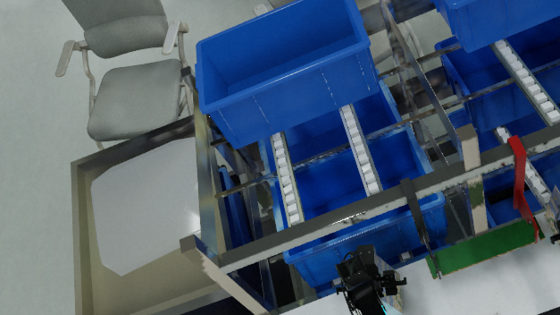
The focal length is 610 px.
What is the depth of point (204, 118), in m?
1.928
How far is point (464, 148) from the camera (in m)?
1.356
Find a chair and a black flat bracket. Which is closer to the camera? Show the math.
Chair: at (136, 115), depth ≈ 274.4 cm
Black flat bracket: at (414, 200), depth ≈ 145.4 cm
Comparison: 145.4 < 274.4
Answer: black flat bracket
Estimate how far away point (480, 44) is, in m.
1.671
